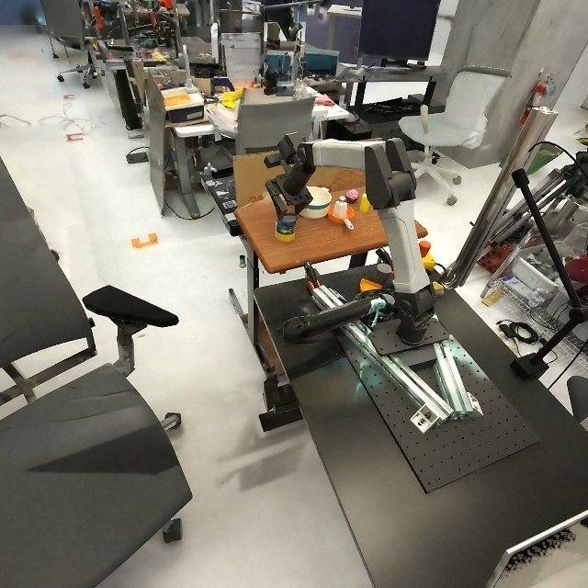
The camera sees the white chair at x=420, y=138 at a depth of 266 centimetres.
The estimated depth of point x=186, y=398 from the camera is 159 centimetres.
From the viewpoint of this photo, point x=298, y=480 is 138 centimetres away.
The distance from the white chair at x=420, y=138 to point x=412, y=427 is 242 centimetres.
In camera coordinates, point x=464, y=365 has a depth of 93 centimetres.
The camera sees point x=412, y=427 at a depth of 81 centimetres.
Of point x=73, y=242 and point x=368, y=384, the shallower in depth is point x=368, y=384.
Measured from the camera, point x=456, y=334 is 102 centimetres away.
